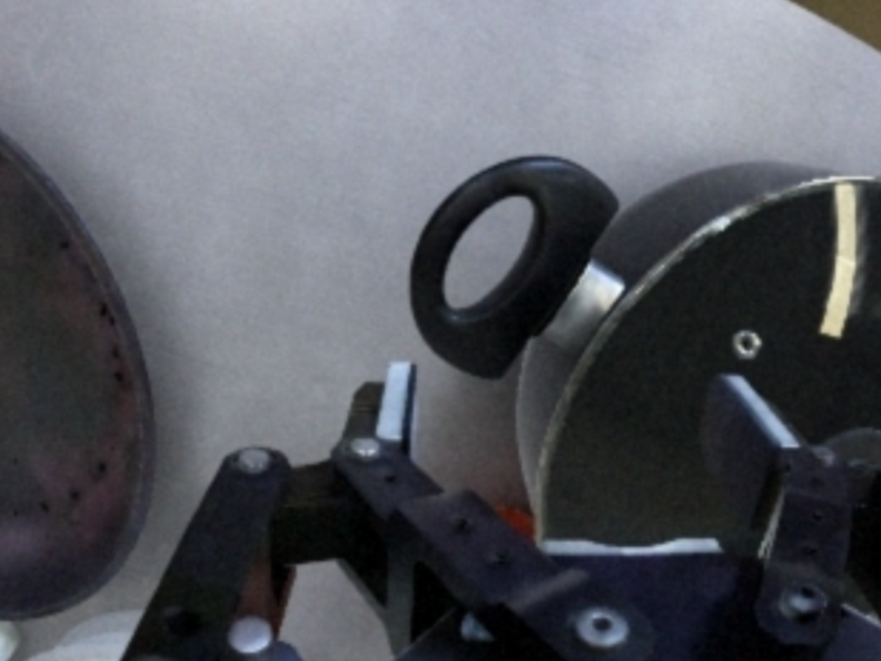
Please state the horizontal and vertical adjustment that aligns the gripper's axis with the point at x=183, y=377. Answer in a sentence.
To line the gripper up with the point at x=183, y=377 in its own frame, it should move 6.5 inches left and 2.9 inches down.

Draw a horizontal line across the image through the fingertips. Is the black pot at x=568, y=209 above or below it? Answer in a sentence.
The black pot at x=568, y=209 appears above the fingertips in the image.

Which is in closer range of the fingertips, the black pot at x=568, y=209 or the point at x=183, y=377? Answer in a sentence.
Weighing the black pot at x=568, y=209 against the point at x=183, y=377, the one closer to the hand is the black pot at x=568, y=209.

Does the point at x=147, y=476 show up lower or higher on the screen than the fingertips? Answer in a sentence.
The point at x=147, y=476 is lower in the picture.

